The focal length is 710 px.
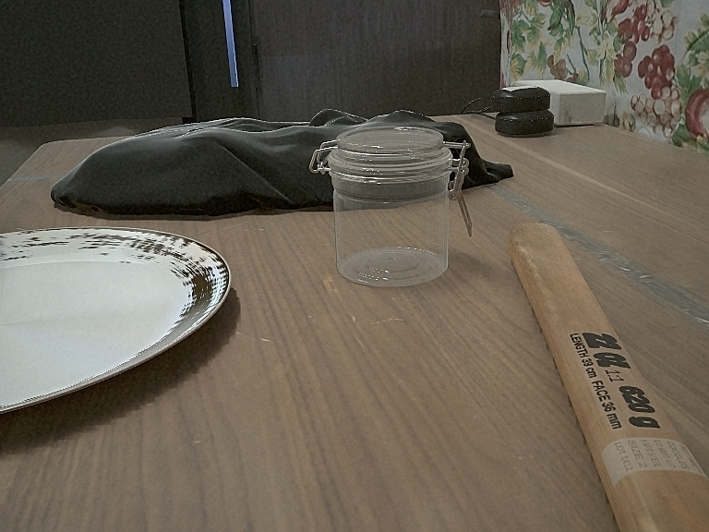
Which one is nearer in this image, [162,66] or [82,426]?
[82,426]

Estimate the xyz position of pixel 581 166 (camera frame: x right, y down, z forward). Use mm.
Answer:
(237, -104, 731)

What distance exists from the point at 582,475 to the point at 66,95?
193.5cm

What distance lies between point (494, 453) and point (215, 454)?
11.4 centimetres

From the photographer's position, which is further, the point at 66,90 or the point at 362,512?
the point at 66,90

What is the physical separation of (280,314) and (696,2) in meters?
0.626

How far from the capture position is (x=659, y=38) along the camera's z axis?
82.1 cm

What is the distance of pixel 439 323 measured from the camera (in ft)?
1.310

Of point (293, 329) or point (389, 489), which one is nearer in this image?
point (389, 489)

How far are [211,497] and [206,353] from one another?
4.66 inches

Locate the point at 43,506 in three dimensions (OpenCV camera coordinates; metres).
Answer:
(-0.115, 0.090, 0.270)

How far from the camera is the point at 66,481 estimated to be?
0.928 feet

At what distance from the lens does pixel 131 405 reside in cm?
33.3

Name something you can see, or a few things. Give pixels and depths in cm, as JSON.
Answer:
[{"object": "clear container", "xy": [378, 164], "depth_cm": 42.2}, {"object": "hammer", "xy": [657, 492], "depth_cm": 21.8}, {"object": "white plate", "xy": [61, 332], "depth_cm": 40.1}, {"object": "black adapter", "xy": [529, 127], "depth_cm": 87.5}]

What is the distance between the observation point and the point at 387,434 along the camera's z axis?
0.990 ft

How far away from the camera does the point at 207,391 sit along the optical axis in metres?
0.342

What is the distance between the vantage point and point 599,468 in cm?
25.0

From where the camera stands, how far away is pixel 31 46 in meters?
1.856
